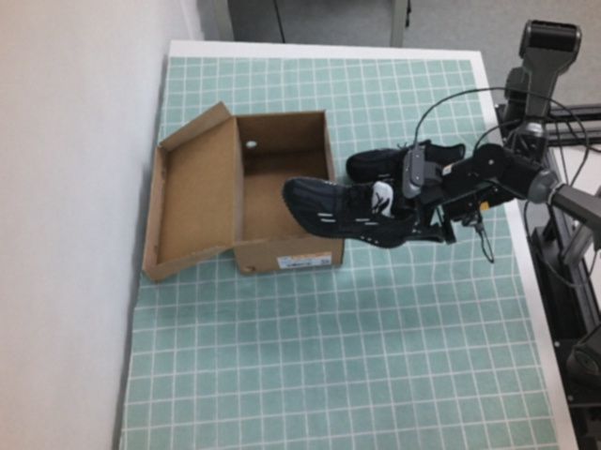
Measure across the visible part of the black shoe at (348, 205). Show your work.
True span ≈ 10.5 cm
Edges: (343, 238), (352, 184)
Span in the image = √((352 - 343)² + (238 - 184)²) = 55 px
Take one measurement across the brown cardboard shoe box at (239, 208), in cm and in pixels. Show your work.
True span ≈ 34.6 cm
Edges: (232, 115), (245, 274)
Span in the image = √((245 - 232)² + (274 - 115)²) = 160 px
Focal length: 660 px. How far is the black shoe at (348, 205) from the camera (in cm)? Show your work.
Depth = focal length × true span / span in the image = 660 × 10.5 / 55 = 126.0 cm
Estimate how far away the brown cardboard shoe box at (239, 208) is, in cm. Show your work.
Depth = focal length × true span / span in the image = 660 × 34.6 / 160 = 142.7 cm
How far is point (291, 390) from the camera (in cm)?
123.4
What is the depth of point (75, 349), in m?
1.07
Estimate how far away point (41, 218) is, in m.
0.96
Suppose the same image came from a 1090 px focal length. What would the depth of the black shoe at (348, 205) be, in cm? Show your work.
Depth = focal length × true span / span in the image = 1090 × 10.5 / 55 = 208.1 cm
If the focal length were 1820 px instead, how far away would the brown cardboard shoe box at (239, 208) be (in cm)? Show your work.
Depth = focal length × true span / span in the image = 1820 × 34.6 / 160 = 393.6 cm
